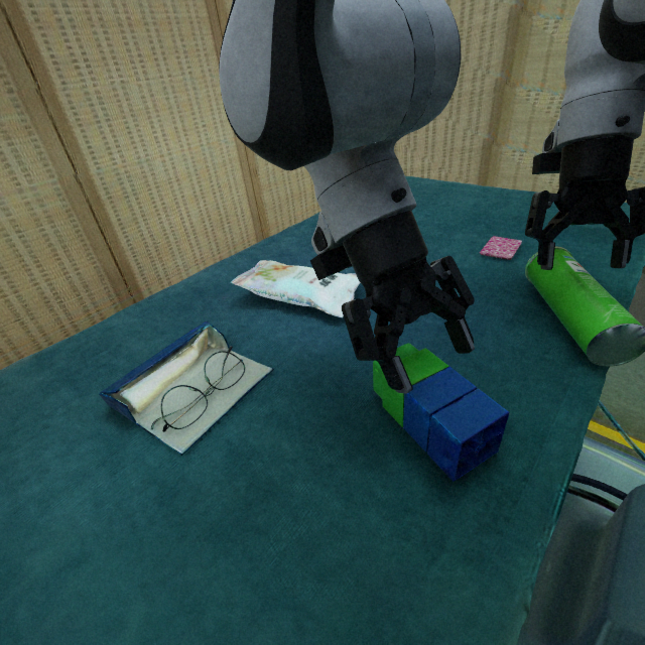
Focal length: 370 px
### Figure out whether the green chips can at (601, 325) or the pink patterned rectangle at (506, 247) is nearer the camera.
the green chips can

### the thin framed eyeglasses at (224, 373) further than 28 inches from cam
no

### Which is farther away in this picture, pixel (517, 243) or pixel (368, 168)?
pixel (517, 243)

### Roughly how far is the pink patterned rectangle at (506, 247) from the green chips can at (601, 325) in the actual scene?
13.1 inches

